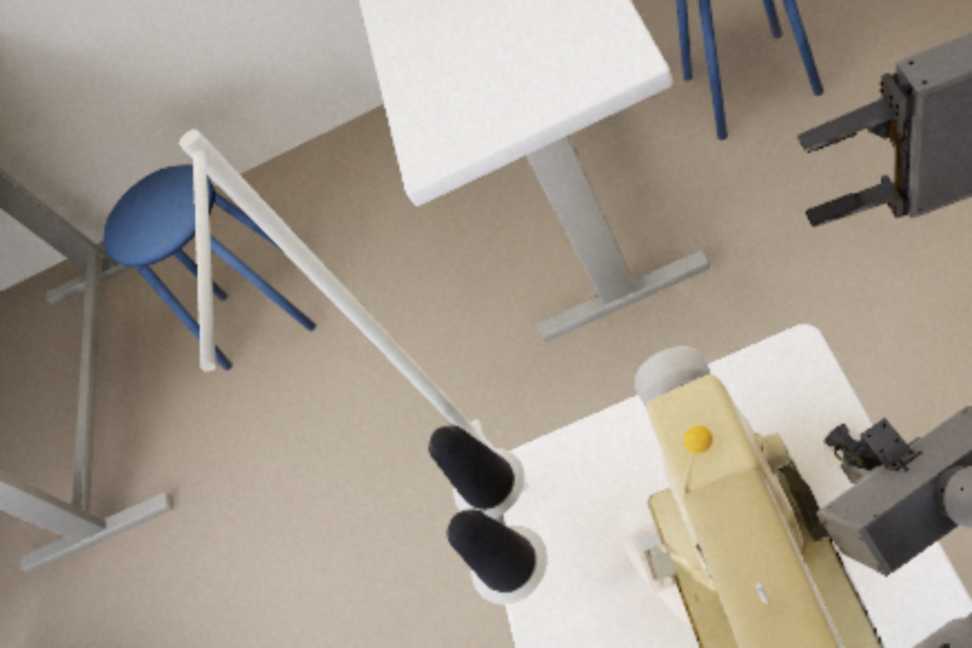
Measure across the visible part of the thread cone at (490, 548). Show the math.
Physical span: about 5.6 cm
Opposite edges: (470, 569), (511, 528)
Span in pixels = sqrt((511 - 470)^2 + (569 - 528)^2) = 58 px
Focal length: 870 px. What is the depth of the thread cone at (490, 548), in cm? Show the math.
Distance = focal length * physical span / span in pixels = 870 * 5.6 / 58 = 84.0 cm
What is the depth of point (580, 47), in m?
1.503
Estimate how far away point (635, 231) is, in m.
2.222
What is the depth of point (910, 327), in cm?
185.7
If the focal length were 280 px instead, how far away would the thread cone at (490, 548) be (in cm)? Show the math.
Distance = focal length * physical span / span in pixels = 280 * 5.6 / 58 = 27.0 cm
